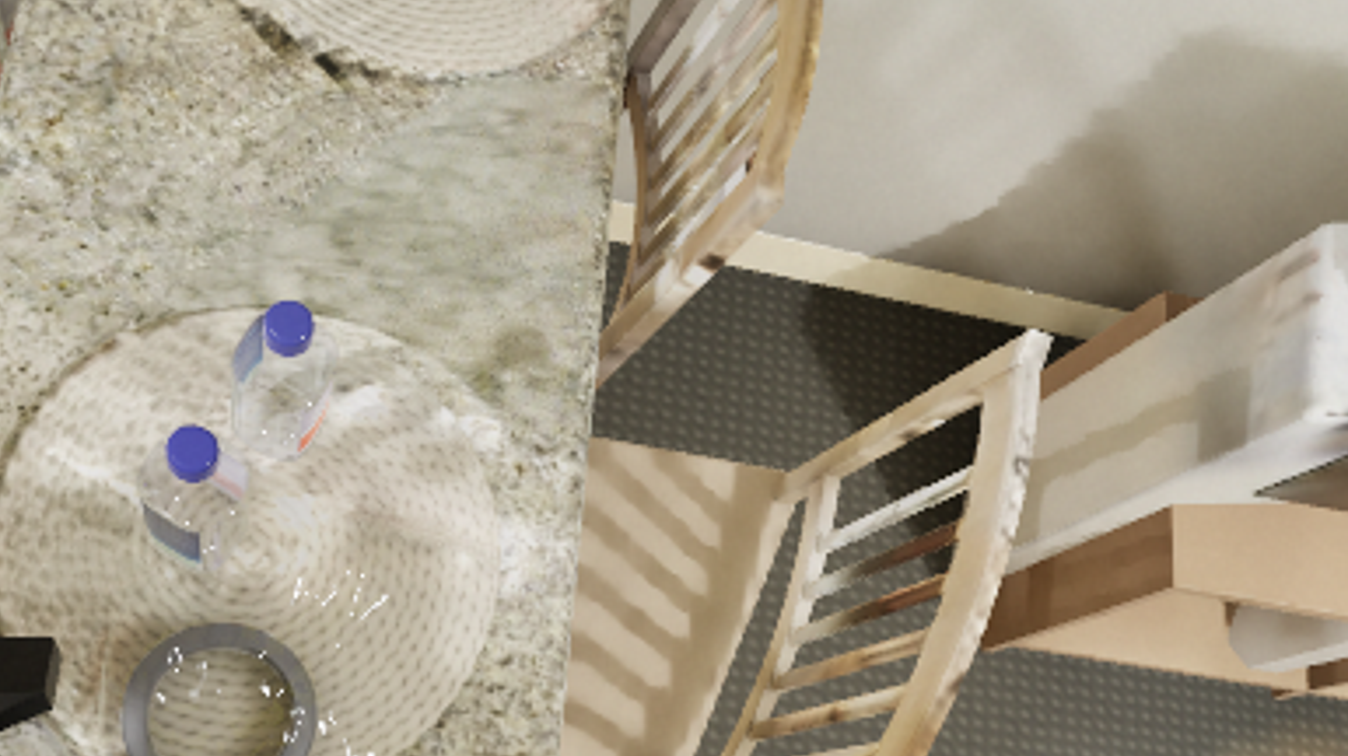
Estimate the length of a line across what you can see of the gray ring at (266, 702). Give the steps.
Actual span ≈ 19.8 cm
Edges: (98, 728), (392, 684)
Span in pixels = sqrt((392 - 98)^2 + (728 - 684)^2) = 297 px
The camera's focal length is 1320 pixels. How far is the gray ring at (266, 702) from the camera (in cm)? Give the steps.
Depth = focal length * actual span / span in pixels = 1320 * 19.8 / 297 = 88.0 cm
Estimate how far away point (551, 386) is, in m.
1.035
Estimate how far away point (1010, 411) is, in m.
1.019
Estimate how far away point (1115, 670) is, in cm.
220.6
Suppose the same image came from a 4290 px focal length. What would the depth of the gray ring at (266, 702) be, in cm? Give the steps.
Depth = focal length * actual span / span in pixels = 4290 * 19.8 / 297 = 286.0 cm
